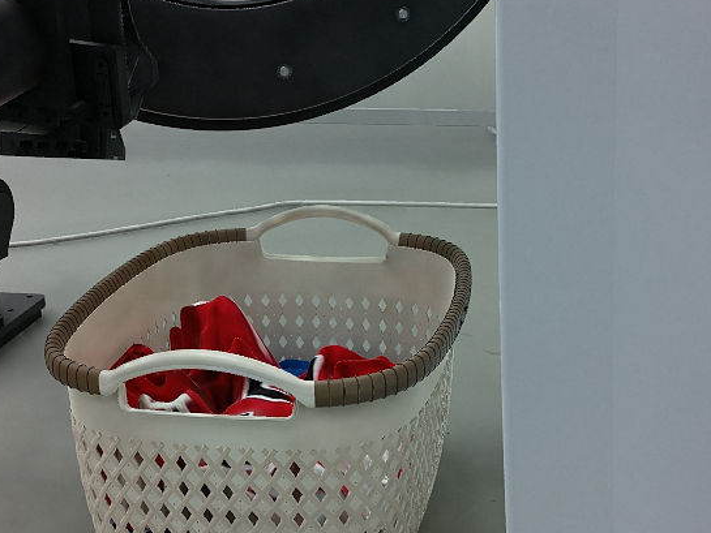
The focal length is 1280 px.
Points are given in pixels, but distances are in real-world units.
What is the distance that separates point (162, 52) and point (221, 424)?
29.7 centimetres

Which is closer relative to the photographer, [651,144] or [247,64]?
[651,144]

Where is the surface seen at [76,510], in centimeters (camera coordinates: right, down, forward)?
(-18.8, 16.4, 85.6)

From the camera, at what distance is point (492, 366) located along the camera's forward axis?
1.081 m

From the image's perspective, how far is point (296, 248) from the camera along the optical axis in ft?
4.710

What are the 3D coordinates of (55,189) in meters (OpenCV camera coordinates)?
(-0.408, -0.105, 1.735)

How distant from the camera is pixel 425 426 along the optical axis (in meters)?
0.732

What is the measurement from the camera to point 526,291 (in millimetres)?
448

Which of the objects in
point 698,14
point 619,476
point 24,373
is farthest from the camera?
point 24,373

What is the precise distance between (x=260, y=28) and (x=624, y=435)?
0.490 metres

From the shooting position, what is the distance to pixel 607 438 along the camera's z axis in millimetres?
458

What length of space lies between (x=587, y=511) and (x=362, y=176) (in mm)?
1311

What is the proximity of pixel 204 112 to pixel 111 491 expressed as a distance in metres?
0.284

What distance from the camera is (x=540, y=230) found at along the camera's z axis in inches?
17.33

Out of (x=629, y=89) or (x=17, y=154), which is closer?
(x=629, y=89)

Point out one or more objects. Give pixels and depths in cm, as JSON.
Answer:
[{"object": "beige laundry basket", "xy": [415, 411], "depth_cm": 71.1}]

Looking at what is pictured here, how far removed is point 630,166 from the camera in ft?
1.404

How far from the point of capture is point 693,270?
0.434m
